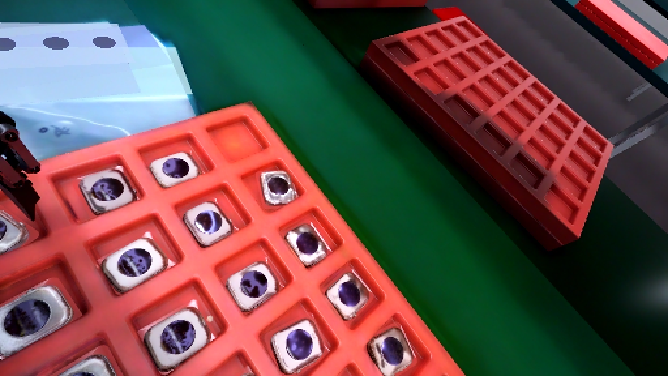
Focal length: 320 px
From this photo, how wide is the watch near x=248, y=294 in cm? Tell me briefly.
The watch near x=248, y=294 is approximately 4.6cm in width.

Compute the depth of the tray near x=560, y=171 in camera coordinates. [cm] Answer in a sentence.
The camera sees the tray near x=560, y=171 at a depth of 60.2cm.

Which is the more faraway one, the watch near x=248, y=294 or the translucent sheet near x=153, y=76? Answer in a sentence.
Of the watch near x=248, y=294 and the translucent sheet near x=153, y=76, the one sitting further away is the translucent sheet.

